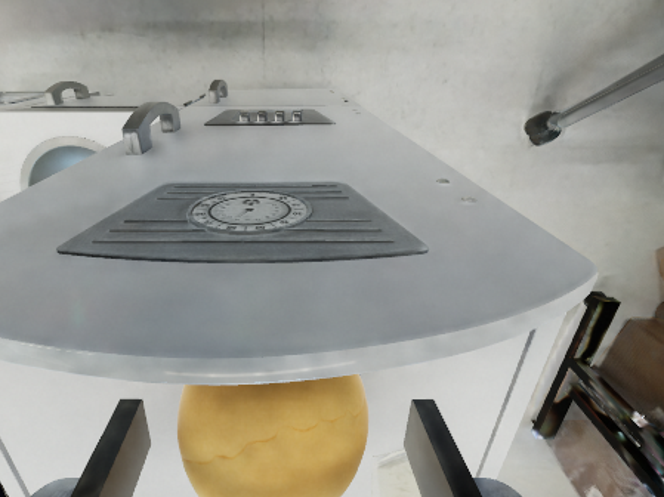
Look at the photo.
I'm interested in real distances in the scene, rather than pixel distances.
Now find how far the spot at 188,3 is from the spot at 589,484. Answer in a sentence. I get 1668 mm.
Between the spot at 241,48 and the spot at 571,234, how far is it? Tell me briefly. Approximately 958 mm.
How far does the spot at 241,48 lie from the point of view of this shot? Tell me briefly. Roughly 829 mm from the viewpoint.
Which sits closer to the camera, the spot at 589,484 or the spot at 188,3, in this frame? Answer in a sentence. The nearer one is the spot at 188,3.
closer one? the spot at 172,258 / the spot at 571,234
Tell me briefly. The spot at 172,258.
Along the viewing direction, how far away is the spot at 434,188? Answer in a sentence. The camera is 221 mm from the spot at 434,188.
